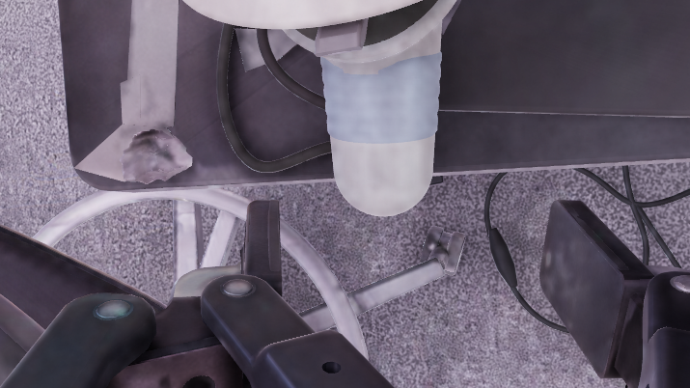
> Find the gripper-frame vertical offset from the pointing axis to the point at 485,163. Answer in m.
Move 0.025 metres down.
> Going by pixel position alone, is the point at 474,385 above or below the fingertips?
In the 2D image, the point at 474,385 is below the fingertips.
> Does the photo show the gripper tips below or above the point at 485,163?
The gripper tips appear below the point at 485,163 in the photo.
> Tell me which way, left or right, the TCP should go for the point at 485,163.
Easy: right.
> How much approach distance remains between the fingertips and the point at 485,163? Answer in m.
0.108 metres from the fingertips.
